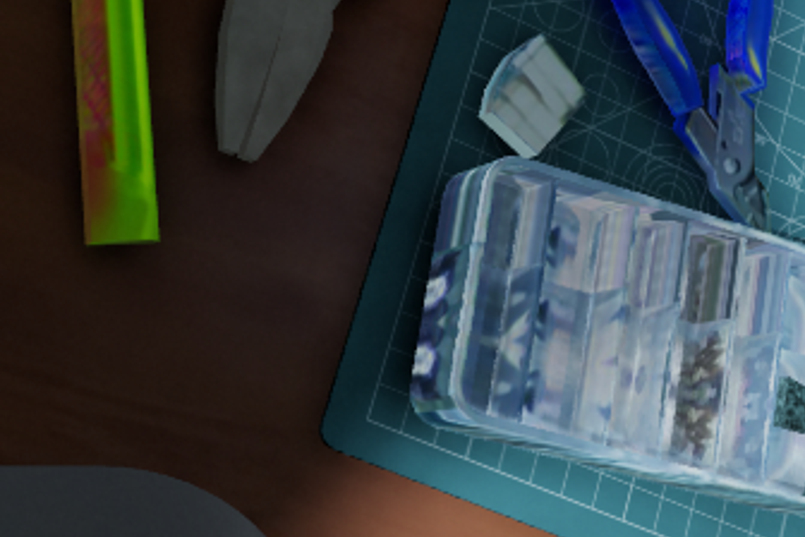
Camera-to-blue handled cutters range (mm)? 553
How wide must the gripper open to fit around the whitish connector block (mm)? 28
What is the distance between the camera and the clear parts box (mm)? 515
